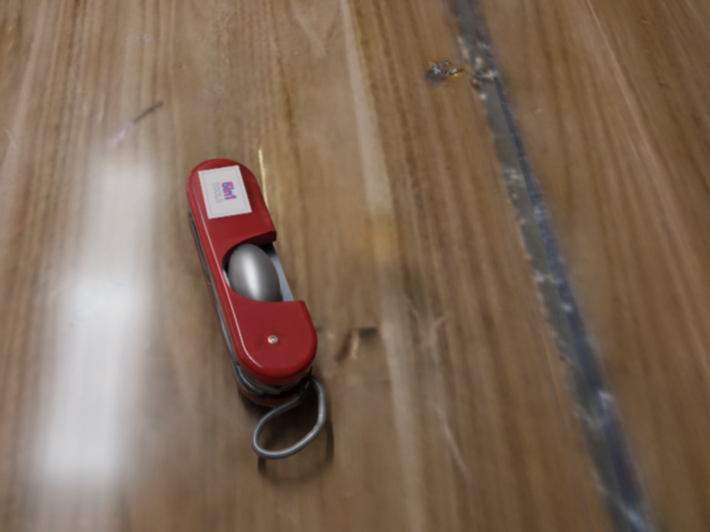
Which is the more distant of the red swiss knife near column 268, row 346 and the point at column 158, row 114?
Answer:
The point at column 158, row 114
How far off is the point at column 605, row 270 from whoever took this picture?
Answer:
Approx. 13.7 in
Roughly how far is the red swiss knife near column 268, row 346 from the point at column 44, row 354 in the actual scene?
Answer:
Approx. 3.8 in
How far are the point at column 605, row 270 and the point at column 158, row 114 from each other?
Answer:
Approx. 9.6 in
Distance of the point at column 403, row 127 from camera < 30 in? Reply YES or NO.
Answer:
YES
Between the point at column 83, row 482 and the point at column 373, row 394, how far is it?
Answer:
Approx. 4.6 in
Along the viewing direction, how far away is the point at column 470, row 524?
Answer:
Approx. 10.6 in
